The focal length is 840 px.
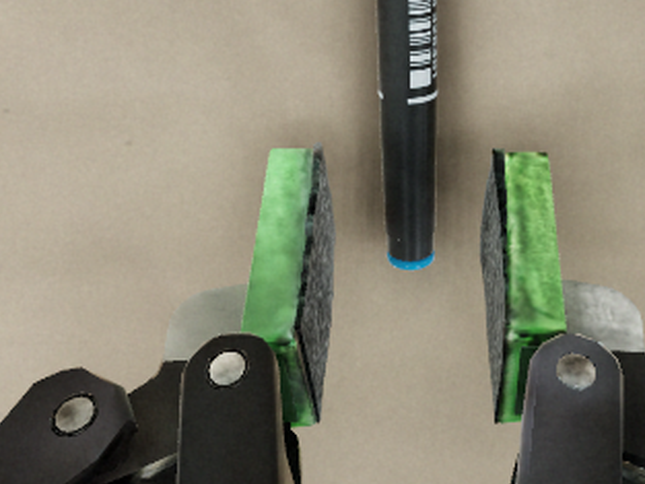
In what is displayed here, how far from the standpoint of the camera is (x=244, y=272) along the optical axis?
0.577 feet

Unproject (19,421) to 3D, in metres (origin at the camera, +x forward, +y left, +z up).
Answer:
(0.112, 0.036, -0.021)

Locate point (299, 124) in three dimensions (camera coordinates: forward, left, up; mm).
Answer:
(158, 4, 22)

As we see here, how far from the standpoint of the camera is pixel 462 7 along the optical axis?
0.468ft

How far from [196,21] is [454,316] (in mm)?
78

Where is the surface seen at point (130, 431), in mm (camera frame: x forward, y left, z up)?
(115, 24, -23)

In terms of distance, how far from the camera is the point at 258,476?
10.4 cm

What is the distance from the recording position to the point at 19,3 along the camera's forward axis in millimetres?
152

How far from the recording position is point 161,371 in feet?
0.398

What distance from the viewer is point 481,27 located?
0.473ft

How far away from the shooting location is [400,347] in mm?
181

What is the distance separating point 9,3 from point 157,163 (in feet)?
0.126

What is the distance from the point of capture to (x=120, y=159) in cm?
16.6

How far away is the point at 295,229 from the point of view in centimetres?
13.0
